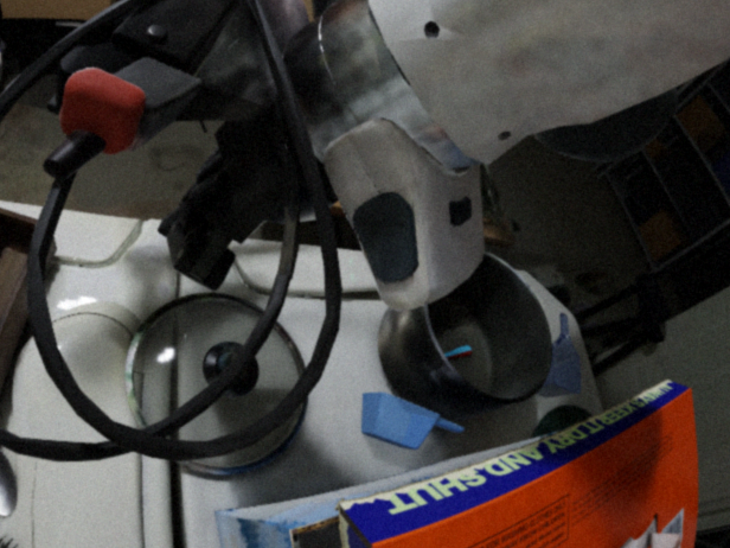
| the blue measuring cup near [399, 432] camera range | 17.1 inches |
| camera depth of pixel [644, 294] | 64.0 inches |
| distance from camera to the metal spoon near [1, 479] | 10.2 inches |
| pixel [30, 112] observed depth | 52.5 inches |
